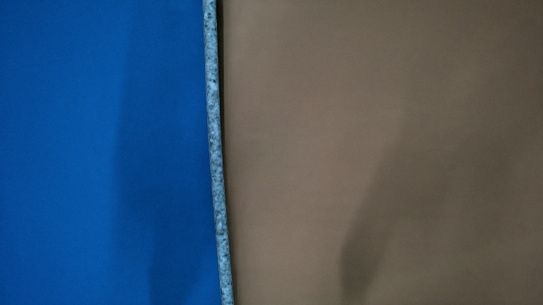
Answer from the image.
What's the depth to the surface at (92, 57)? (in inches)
6.0
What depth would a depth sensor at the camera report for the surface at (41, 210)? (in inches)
6.2
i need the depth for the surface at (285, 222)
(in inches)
6.7
